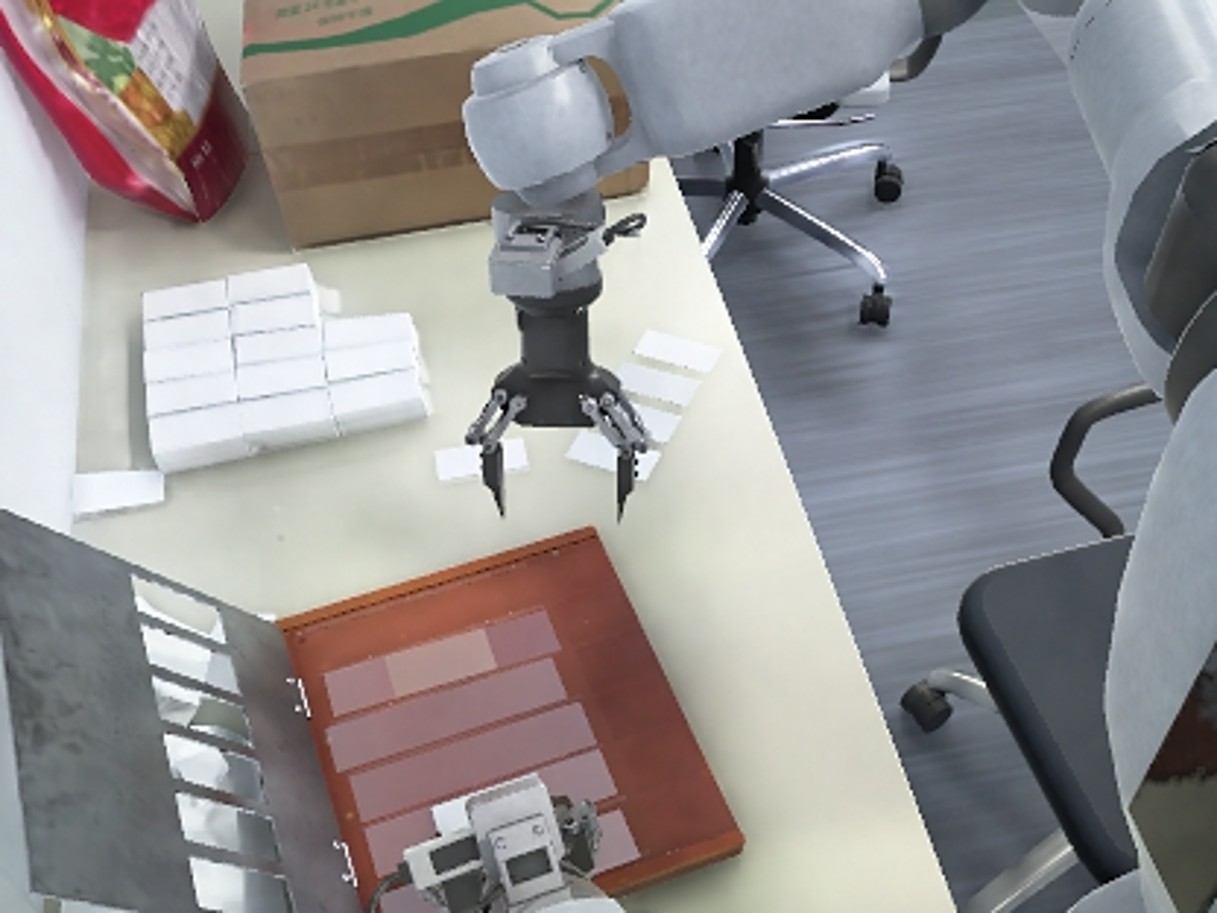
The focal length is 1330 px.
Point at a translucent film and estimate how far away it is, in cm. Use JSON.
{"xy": [490, 759], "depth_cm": 94.6}
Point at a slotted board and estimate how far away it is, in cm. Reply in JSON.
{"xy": [130, 809], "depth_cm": 75.2}
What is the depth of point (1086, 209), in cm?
258.9
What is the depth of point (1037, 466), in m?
2.161
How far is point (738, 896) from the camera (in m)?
0.897
